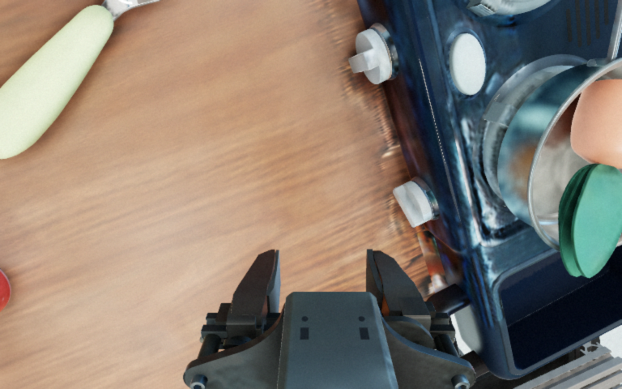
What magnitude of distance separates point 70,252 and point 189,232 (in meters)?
0.067

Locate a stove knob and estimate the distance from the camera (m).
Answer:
(415,210), 0.216 m

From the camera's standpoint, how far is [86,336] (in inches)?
8.75

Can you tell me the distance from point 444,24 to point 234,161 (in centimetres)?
13.2

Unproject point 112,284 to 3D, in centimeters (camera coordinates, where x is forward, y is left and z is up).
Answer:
(21.5, 12.3, -5.6)

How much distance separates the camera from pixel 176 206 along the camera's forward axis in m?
0.207

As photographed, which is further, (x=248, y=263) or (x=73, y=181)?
(x=248, y=263)

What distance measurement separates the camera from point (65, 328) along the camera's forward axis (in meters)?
0.217

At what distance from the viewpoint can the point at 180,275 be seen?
0.729 ft

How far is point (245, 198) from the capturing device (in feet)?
0.704

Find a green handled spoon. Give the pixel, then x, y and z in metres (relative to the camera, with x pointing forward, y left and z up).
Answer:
(28,112), at (0.161, 0.131, 0.038)

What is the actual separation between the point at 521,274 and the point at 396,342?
21.6 centimetres

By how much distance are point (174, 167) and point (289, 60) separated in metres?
0.089

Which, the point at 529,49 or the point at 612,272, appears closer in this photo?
the point at 529,49

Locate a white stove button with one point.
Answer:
(469,50)

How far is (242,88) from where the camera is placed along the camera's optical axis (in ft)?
0.633

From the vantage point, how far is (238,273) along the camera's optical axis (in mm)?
231

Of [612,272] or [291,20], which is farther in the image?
[612,272]

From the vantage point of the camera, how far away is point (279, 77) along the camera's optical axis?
19.5cm

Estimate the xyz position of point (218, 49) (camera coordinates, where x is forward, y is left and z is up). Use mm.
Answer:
(184, 49, 77)
